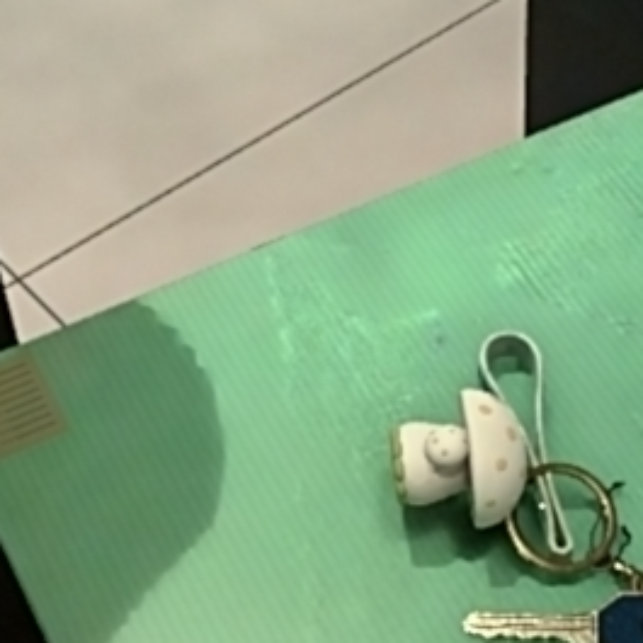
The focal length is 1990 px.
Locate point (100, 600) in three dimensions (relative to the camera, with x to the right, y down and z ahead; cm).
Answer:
(-6.0, 7.6, 54.8)

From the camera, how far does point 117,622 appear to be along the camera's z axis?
0.544m

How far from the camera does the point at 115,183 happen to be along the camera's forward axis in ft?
5.060

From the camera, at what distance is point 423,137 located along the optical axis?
1.556m

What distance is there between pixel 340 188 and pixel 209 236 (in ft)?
0.357

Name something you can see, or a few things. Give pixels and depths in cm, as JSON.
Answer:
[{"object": "keychain", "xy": [476, 445], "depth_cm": 53.0}]

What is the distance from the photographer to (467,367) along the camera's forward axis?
0.591m

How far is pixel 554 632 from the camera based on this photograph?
1.740 feet

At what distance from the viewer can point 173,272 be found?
1.475 meters

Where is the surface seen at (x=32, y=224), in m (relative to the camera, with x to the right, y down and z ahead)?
(-0.218, -0.074, 1.518)

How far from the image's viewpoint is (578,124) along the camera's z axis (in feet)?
2.137

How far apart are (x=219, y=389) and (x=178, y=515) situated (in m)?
0.045

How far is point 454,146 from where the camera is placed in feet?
5.074
